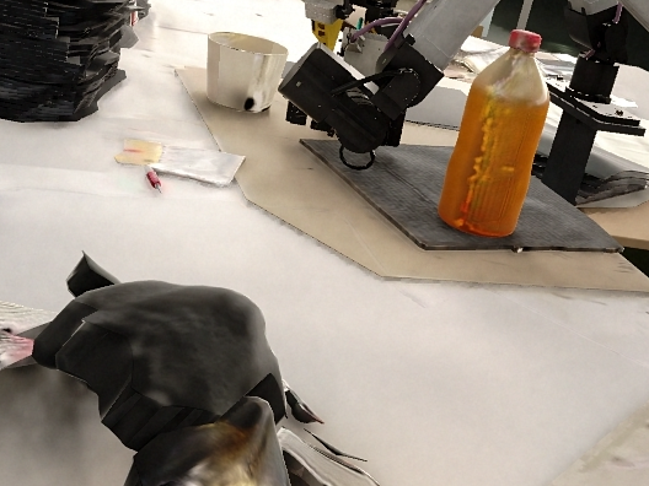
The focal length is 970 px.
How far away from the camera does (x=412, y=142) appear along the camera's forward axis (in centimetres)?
136.5

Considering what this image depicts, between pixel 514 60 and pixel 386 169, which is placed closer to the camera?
pixel 514 60

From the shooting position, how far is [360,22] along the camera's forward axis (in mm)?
1294

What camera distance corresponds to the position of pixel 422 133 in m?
1.425

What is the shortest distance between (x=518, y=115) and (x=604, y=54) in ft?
1.473

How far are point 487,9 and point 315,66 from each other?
0.197 meters

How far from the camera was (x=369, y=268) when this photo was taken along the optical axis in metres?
0.929

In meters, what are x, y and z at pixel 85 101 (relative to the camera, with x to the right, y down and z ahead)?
(-0.291, -0.173, 1.184)

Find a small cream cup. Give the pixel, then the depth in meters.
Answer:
[257, 71], 1.302 meters

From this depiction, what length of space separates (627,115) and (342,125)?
508mm

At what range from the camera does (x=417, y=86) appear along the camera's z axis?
1.051 metres

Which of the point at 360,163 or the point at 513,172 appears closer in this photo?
the point at 513,172

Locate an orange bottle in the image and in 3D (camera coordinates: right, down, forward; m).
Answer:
(498, 163), at (0.183, -0.083, 1.018)

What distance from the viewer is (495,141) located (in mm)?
1010

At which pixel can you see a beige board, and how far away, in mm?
(271, 166), 1146 mm

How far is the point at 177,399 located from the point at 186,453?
0.120 feet

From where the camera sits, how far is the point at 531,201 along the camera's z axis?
3.965 ft

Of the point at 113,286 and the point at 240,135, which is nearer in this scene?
the point at 113,286

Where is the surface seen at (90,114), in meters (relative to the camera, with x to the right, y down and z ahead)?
(-0.287, -0.158, 1.195)

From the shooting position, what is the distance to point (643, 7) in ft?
3.416
